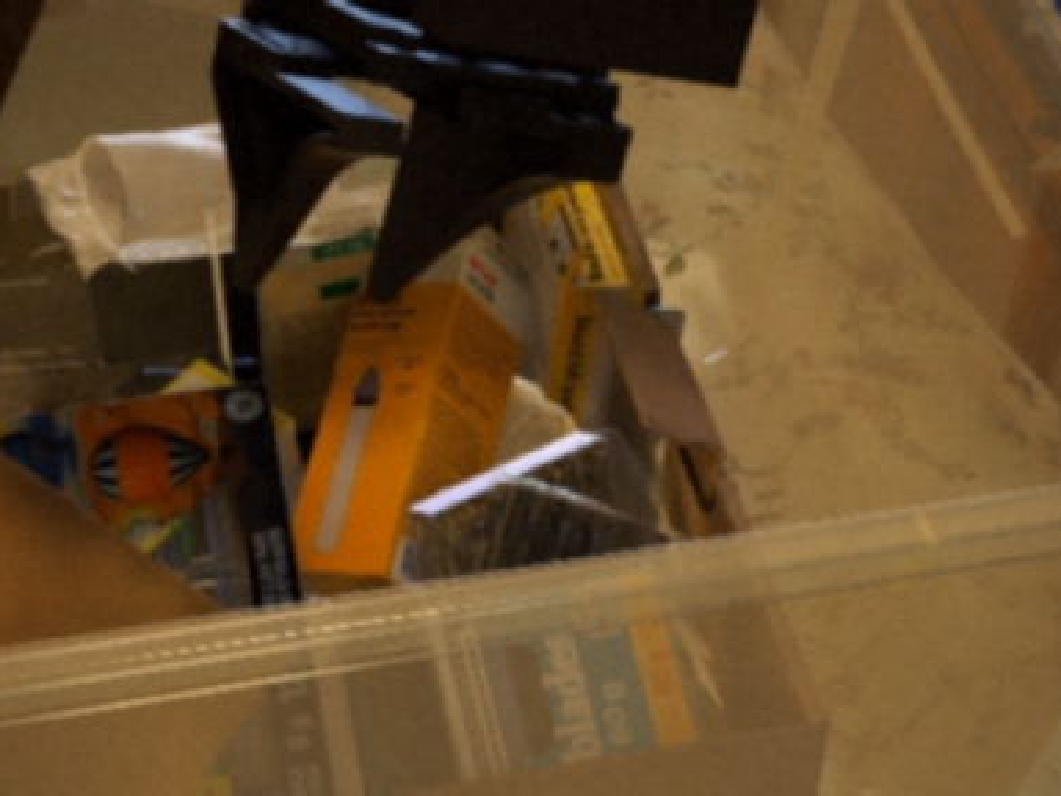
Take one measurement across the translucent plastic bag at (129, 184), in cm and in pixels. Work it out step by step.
Real span ≈ 4.3 cm
Opposite edges: (121, 135), (143, 259)
Span in pixels = √((143 − 121)² + (259 − 135)²) = 126 px
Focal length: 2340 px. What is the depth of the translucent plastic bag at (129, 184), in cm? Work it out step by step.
Distance = focal length × real span / span in pixels = 2340 × 4.3 / 126 = 79.9 cm
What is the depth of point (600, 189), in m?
0.865
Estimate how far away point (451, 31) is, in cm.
59.9
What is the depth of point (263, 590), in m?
0.780
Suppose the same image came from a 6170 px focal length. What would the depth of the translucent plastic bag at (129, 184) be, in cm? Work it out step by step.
Distance = focal length × real span / span in pixels = 6170 × 4.3 / 126 = 210.6 cm
